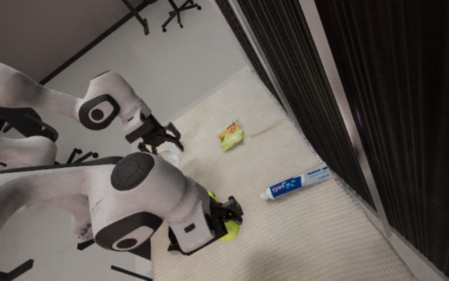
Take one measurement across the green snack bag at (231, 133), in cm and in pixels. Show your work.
Physical size ≈ 8.8 cm
Edges: (220, 141), (240, 128)
Apparent size = √((240 − 220)² + (141 − 128)²) = 24 px
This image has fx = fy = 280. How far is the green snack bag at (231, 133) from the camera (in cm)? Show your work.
Distance from the camera = focal length × physical size / apparent size = 280 × 8.8 / 24 = 102.7 cm
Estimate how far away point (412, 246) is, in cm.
107.3
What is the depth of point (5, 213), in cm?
40.6
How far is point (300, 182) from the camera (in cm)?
75.0
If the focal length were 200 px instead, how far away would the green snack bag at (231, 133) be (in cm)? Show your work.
Distance from the camera = focal length × physical size / apparent size = 200 × 8.8 / 24 = 73.3 cm
